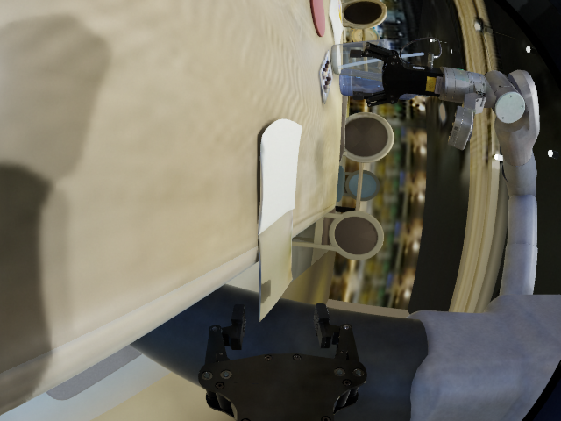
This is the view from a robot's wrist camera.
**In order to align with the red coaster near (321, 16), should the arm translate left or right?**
Right.

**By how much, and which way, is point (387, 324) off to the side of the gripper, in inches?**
Right: 5.0 inches.

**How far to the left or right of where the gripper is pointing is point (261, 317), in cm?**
Left: 1.5 centimeters.

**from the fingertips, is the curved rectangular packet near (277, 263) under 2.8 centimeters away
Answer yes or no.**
No.

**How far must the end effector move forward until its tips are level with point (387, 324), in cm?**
5.2 centimeters.

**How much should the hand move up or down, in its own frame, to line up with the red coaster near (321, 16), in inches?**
Up: 12.8 inches.

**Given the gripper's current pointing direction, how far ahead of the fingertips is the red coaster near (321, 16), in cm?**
20.9 centimeters.

